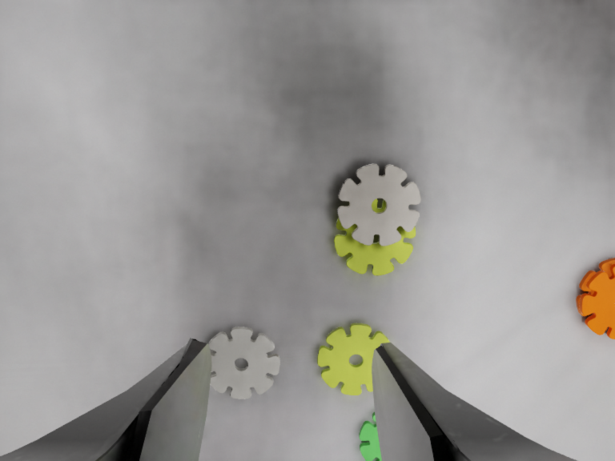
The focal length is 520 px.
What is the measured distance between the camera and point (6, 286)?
0.21m

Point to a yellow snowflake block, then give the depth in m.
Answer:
(343, 370), 0.217 m

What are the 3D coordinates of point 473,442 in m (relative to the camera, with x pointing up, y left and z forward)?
(-0.032, -0.025, 0.080)

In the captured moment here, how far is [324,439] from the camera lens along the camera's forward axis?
0.748 feet

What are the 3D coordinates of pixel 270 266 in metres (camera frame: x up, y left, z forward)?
(-0.015, 0.015, 0.209)

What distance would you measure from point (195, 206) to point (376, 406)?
4.17 inches

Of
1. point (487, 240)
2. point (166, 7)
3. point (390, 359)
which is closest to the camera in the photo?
point (390, 359)

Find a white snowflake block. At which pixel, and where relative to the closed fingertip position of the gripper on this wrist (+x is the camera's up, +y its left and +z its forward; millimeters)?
(376, 224), offset (31, -31, 61)

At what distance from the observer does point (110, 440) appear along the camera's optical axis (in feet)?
0.26

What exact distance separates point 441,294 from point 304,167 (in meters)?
0.08

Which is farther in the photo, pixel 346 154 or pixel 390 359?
pixel 346 154

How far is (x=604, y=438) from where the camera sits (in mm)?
229

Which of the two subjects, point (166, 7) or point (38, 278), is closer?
point (166, 7)

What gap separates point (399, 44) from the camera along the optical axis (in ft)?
0.62

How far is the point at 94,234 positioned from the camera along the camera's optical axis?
0.20 m

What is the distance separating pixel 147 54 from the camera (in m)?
0.19

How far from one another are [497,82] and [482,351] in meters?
0.11

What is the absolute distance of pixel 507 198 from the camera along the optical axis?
20.4cm

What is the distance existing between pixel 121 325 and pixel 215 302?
40 millimetres
